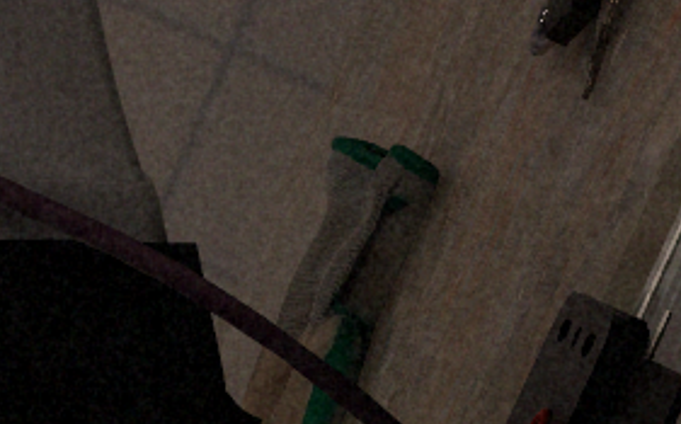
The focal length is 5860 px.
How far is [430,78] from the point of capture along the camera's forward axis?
1.94m

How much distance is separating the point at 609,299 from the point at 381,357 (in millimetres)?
292

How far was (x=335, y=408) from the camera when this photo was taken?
180.7 centimetres

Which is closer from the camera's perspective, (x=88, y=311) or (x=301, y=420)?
(x=88, y=311)

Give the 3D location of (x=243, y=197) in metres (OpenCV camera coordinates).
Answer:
(-0.037, -0.006, 2.219)

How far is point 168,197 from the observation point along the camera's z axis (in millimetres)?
2216

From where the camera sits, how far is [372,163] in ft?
6.12

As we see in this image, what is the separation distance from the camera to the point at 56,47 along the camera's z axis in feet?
4.77

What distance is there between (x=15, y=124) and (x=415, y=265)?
1.275ft

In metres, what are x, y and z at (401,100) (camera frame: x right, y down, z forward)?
(0.021, -0.038, 1.983)

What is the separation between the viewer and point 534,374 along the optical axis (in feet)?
4.77

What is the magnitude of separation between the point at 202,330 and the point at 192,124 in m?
0.80

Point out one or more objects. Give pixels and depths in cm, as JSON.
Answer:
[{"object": "work glove", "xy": [369, 216], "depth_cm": 183.2}]

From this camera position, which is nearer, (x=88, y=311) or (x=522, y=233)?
(x=88, y=311)

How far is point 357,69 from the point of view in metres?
2.12

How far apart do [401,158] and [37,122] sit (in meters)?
0.41

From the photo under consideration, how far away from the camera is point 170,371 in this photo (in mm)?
1399
